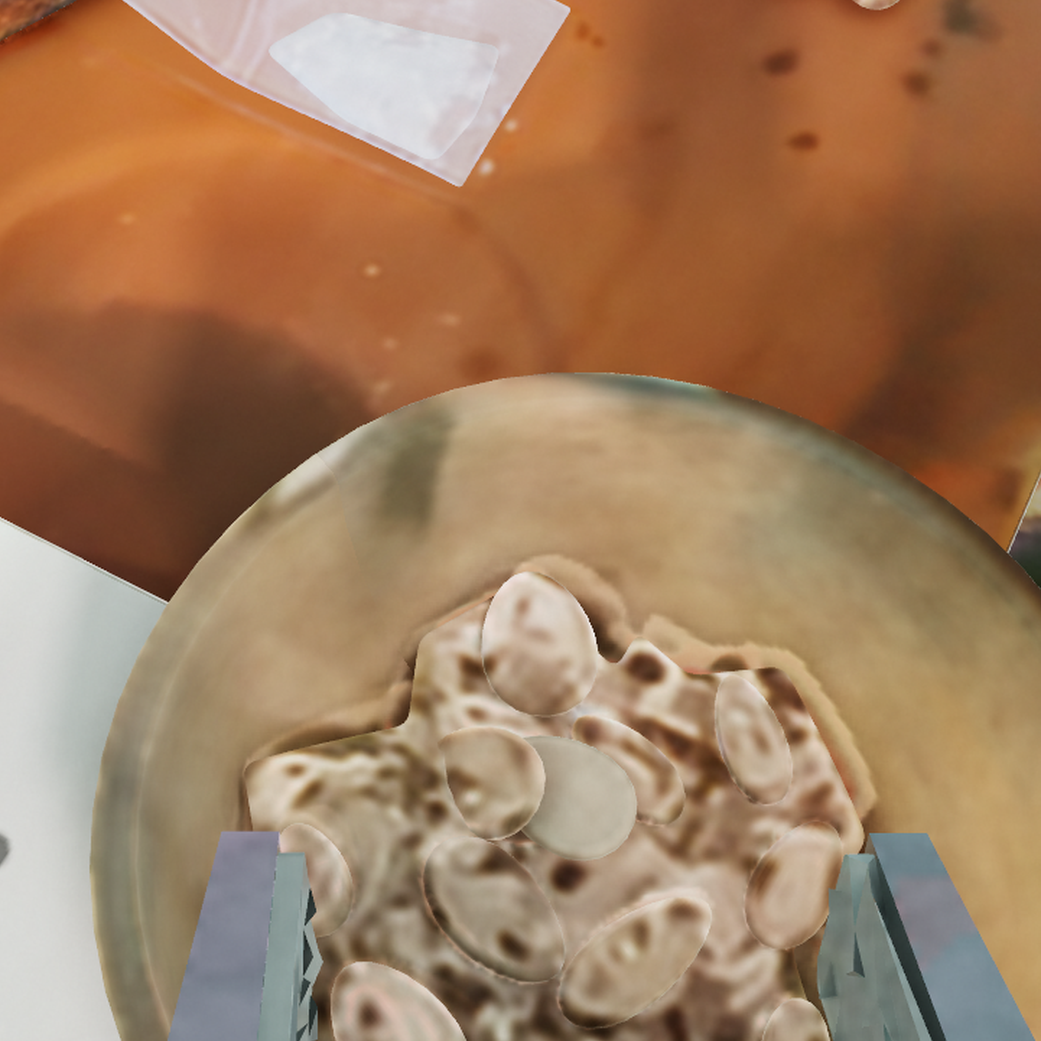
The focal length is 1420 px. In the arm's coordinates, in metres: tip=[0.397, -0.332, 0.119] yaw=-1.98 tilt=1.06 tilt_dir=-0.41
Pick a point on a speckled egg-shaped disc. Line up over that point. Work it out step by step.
Speckled egg-shaped disc: pixel (540, 633)
Where the gripper would land: (533, 1005)
Error right in the image: about 0.002 m
Error up in the image: about 0.042 m
Image right, in the arm's axes = (cos(yaw), sin(yaw)) = (cos(-1.98), sin(-1.98)) = (-0.398, -0.917)
Image up, in the arm's axes = (-sin(yaw), cos(yaw)) = (0.917, -0.398)
Move = error right * image right + error up * image up = 0.002 * (-0.398, -0.917) + 0.042 * (0.917, -0.398) = (0.038, -0.019) m
Target = tip + move = (0.397, -0.332) + (0.038, -0.019) = (0.435, -0.351) m
Distance to move = sqrt(0.038^2 + (-0.019)^2) = 0.042 m
Lined up before moving (within 0.02 m)? 0.042 >= 0.02, so no
